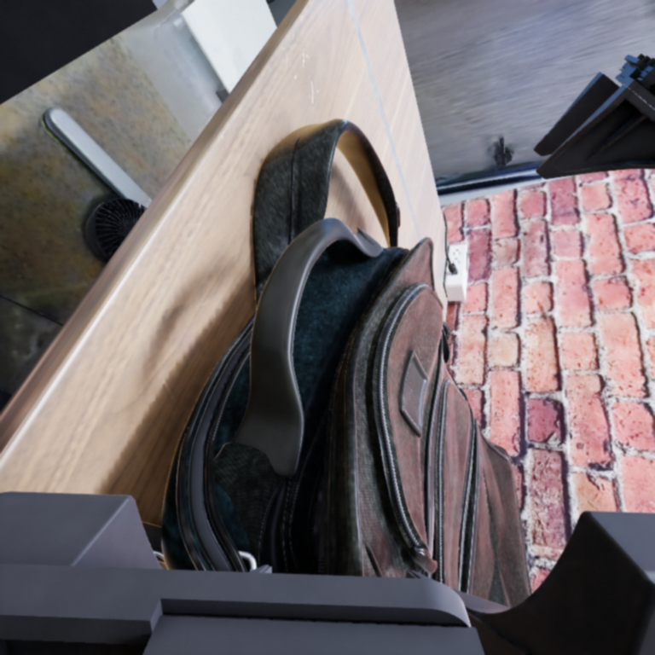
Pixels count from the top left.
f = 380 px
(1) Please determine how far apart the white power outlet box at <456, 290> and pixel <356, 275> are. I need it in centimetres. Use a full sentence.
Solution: As the crow flies, the white power outlet box at <456, 290> to pixel <356, 275> is 75.1 cm.
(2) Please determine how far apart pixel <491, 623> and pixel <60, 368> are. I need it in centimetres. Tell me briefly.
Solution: As the crow flies, pixel <491, 623> to pixel <60, 368> is 18.9 cm.
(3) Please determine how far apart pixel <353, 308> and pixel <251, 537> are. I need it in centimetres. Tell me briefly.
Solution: As the crow flies, pixel <353, 308> to pixel <251, 537> is 14.7 cm.
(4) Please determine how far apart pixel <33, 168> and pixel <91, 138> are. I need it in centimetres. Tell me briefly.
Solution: As the crow flies, pixel <33, 168> to pixel <91, 138> is 17.4 cm.
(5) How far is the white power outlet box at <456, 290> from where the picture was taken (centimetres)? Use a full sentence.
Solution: The depth at the white power outlet box at <456, 290> is 95.5 cm.
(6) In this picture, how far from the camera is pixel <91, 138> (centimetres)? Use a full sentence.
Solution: The estimated depth of pixel <91, 138> from the camera is 102.4 cm.
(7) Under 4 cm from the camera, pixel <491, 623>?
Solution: No.
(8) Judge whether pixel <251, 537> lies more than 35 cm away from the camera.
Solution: No.
